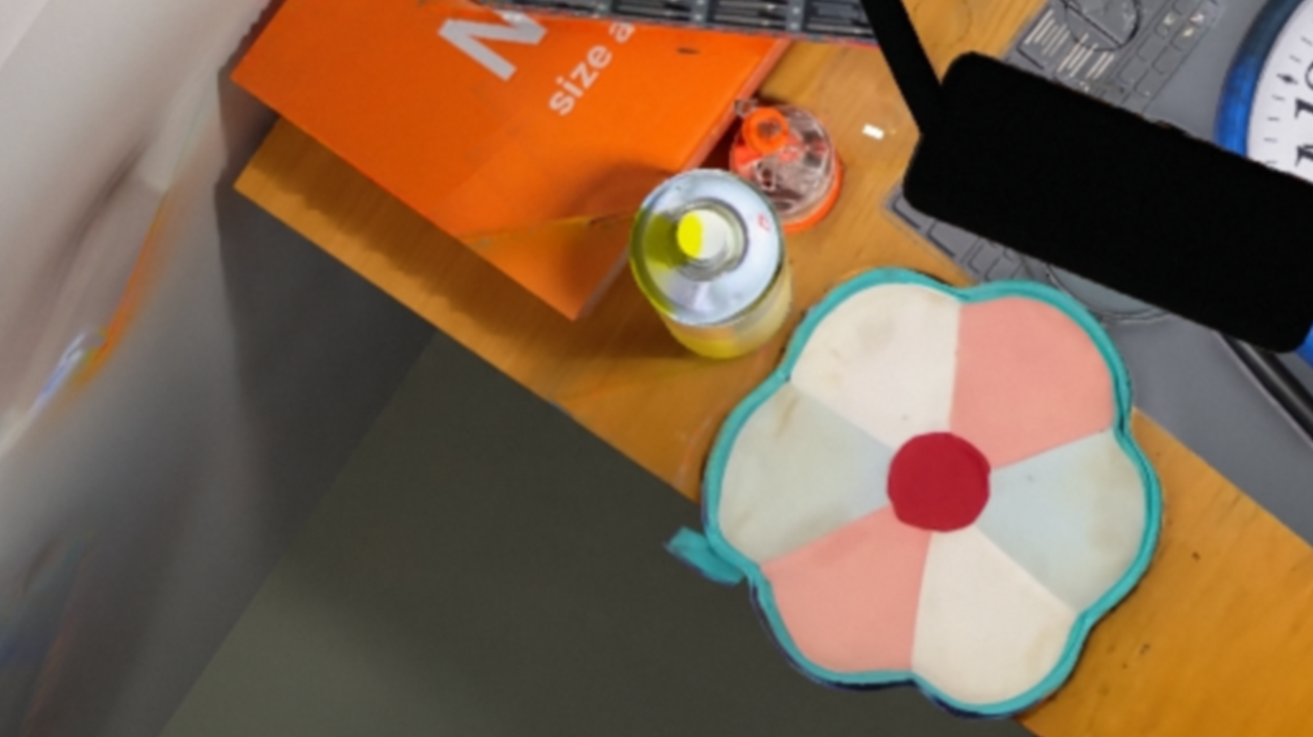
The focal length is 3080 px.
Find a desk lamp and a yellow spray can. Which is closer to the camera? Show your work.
Desk lamp: pixel (1286, 234), depth ≈ 91.9 cm
Yellow spray can: pixel (697, 259), depth ≈ 126.1 cm
Depths: 91.9 < 126.1
Closer to the camera: desk lamp
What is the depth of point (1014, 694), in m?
1.47
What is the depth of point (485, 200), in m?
1.41
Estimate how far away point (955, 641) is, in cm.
147.8
